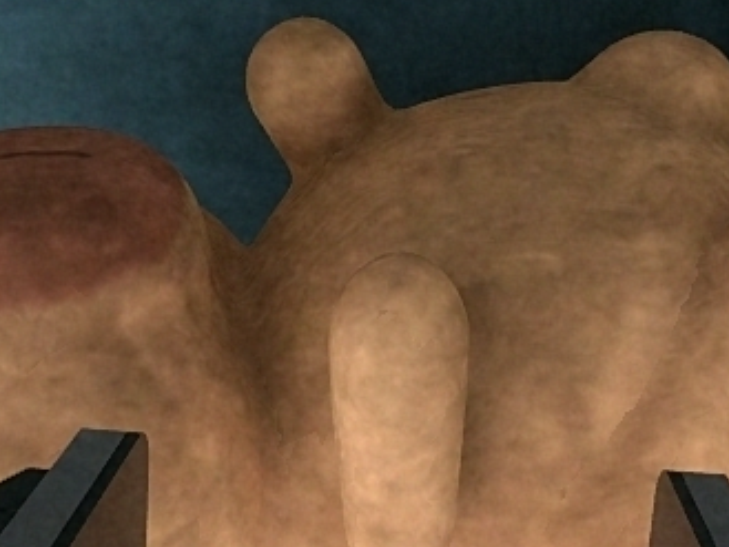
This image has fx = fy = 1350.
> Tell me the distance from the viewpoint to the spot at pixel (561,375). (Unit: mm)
I'd say 226 mm.
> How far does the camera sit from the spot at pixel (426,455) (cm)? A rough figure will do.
Looks like 21 cm.
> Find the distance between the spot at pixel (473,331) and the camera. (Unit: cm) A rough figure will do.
About 23 cm.
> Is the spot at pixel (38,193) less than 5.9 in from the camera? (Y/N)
N
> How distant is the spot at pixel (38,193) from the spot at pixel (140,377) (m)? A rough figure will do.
It's about 0.04 m.
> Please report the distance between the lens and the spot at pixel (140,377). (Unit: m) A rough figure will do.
Roughly 0.23 m.
